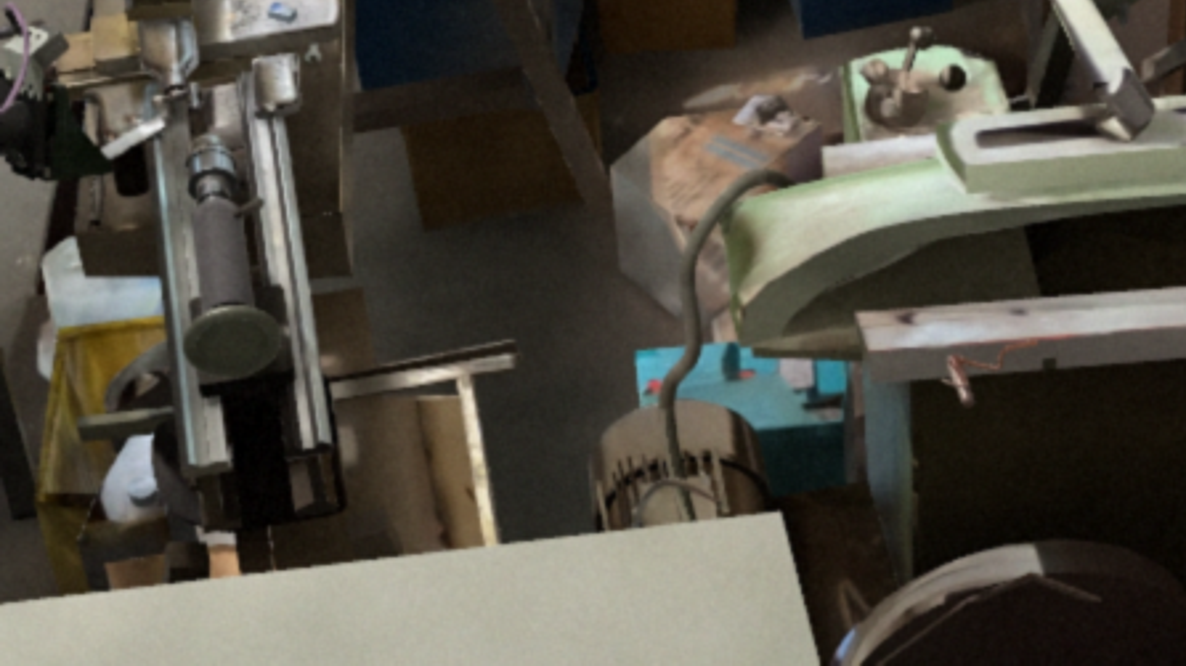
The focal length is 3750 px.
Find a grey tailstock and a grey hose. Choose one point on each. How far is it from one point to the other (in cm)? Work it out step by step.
Grey tailstock: at (256, 356), depth: about 372.7 cm
Grey hose: at (728, 200), depth: about 404.3 cm
Difference across the image: about 49.8 cm
Depth difference = 404.3 - 372.7 = 31.6 cm
Distance = sqrt(difference across the image^2 + depth difference^2) = sqrt(49.8^2 + 31.6^2) = 59.0 cm
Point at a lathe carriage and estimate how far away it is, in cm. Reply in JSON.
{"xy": [112, 72], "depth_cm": 412.7}
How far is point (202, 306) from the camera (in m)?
3.730
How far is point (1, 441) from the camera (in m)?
5.078
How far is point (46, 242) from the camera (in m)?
5.389
